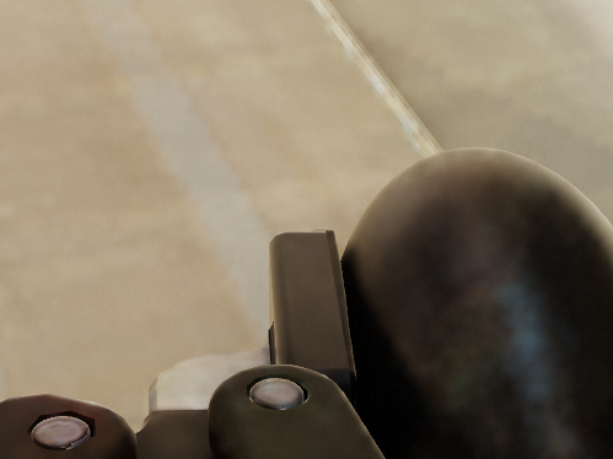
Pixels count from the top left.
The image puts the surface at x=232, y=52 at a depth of 295 mm.
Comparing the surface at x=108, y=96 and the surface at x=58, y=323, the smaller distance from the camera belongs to the surface at x=58, y=323.
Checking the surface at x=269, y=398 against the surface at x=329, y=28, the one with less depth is the surface at x=269, y=398.
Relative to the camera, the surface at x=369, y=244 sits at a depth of 156 mm.
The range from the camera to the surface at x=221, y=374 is 139 mm.
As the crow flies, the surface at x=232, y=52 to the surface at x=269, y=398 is 180 mm.
